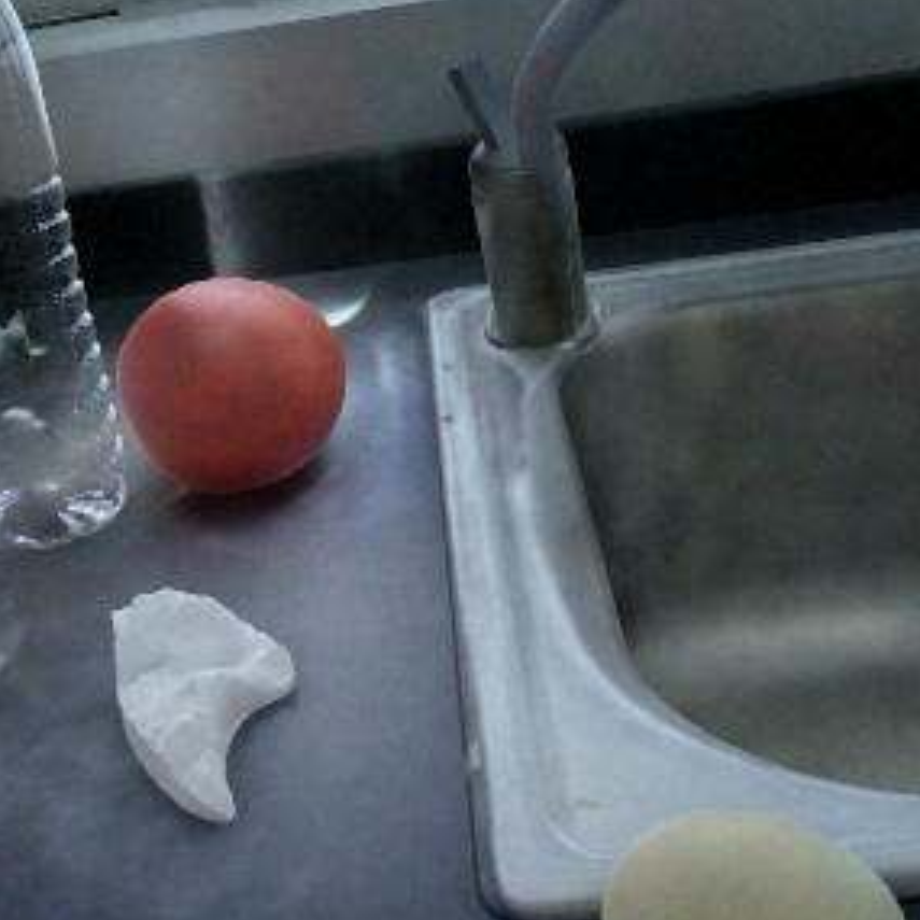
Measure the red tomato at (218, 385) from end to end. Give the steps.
True span ≈ 7.8 cm
Endpoints: (116, 385), (345, 385)
Span in the image = 345 - 116 = 229 px
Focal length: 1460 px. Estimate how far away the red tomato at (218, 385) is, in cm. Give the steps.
Distance = focal length * true span / span in the image = 1460 * 7.8 / 229 = 49.7 cm
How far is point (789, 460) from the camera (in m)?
0.626
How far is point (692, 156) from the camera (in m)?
0.668
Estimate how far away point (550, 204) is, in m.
0.528
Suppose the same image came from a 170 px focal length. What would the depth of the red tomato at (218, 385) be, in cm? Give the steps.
Distance = focal length * true span / span in the image = 170 * 7.8 / 229 = 5.8 cm
